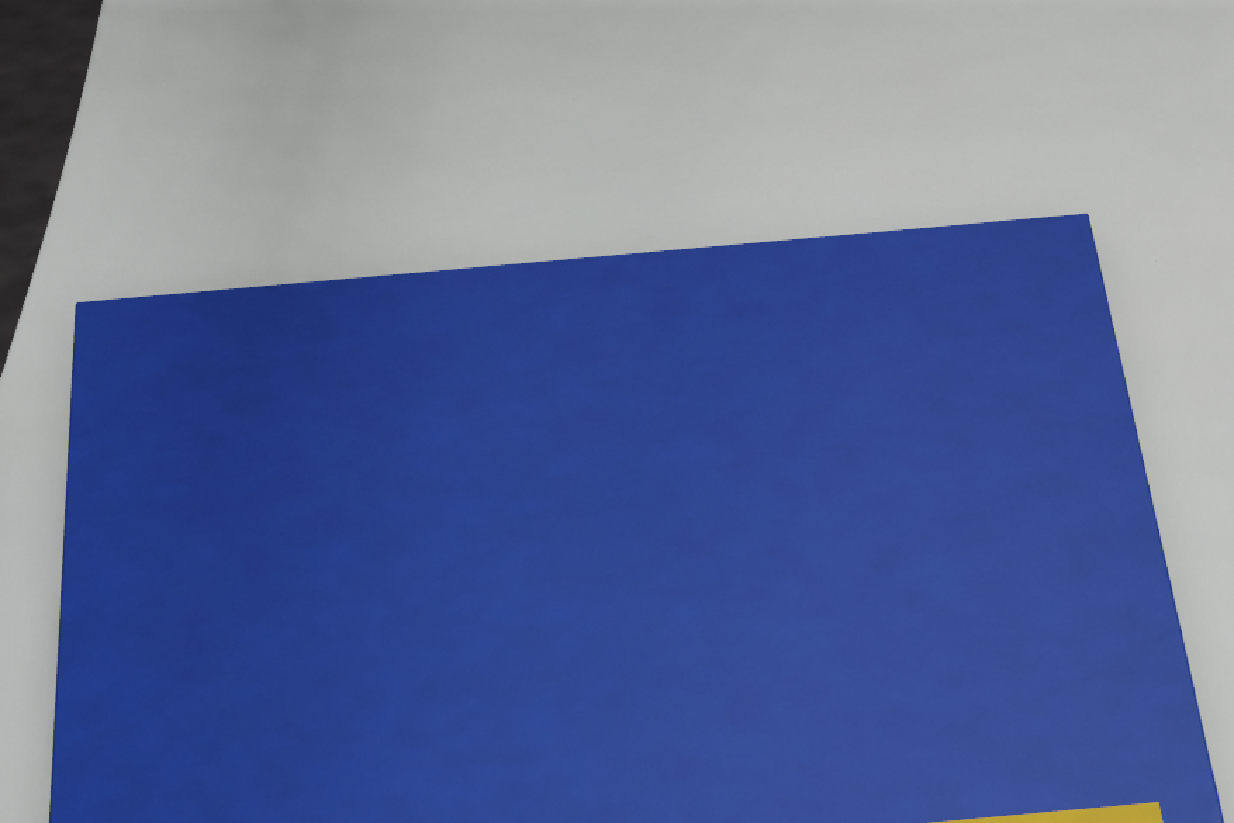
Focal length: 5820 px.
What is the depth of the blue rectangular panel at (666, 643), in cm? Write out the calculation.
Actual span ~ 11.6 cm
Endpoints: (55, 698), (1174, 599)
Apparent span = sqrt((1174 - 55)**2 + (698 - 599)**2) = 1123 px
Distance = focal length * actual span / apparent span = 5820 * 11.6 / 1123 = 60.1 cm
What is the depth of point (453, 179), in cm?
70.8
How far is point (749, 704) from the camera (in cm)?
59.1
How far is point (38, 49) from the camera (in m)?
2.120
